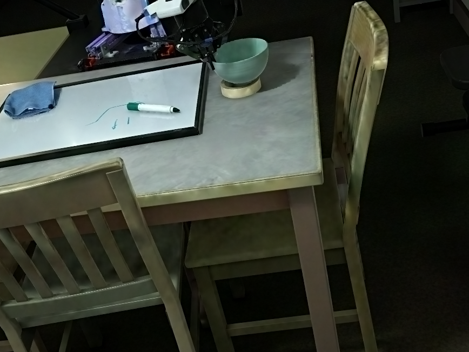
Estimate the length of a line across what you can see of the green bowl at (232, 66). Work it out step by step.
True span ≈ 13.3 cm
Edges: (213, 64), (267, 58)
Span in pixels = sqrt((267 - 213)^2 + (64 - 58)^2) = 54 px
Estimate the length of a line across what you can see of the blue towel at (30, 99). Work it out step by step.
True span ≈ 16.6 cm
Edges: (3, 107), (60, 92)
Span in pixels = sqrt((60 - 3)^2 + (107 - 92)^2) = 59 px
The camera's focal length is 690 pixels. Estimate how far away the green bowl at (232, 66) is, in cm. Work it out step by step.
Depth = focal length * true span / span in pixels = 690 * 13.3 / 54 = 169.9 cm
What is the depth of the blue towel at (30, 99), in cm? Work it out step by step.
Depth = focal length * true span / span in pixels = 690 * 16.6 / 59 = 194.1 cm
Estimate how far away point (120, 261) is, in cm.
146.7
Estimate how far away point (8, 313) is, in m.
1.55
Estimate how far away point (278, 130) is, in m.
1.53
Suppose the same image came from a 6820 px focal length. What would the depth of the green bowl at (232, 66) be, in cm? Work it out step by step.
Depth = focal length * true span / span in pixels = 6820 * 13.3 / 54 = 1679.7 cm
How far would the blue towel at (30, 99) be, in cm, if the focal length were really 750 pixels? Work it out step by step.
Depth = focal length * true span / span in pixels = 750 * 16.6 / 59 = 211.0 cm
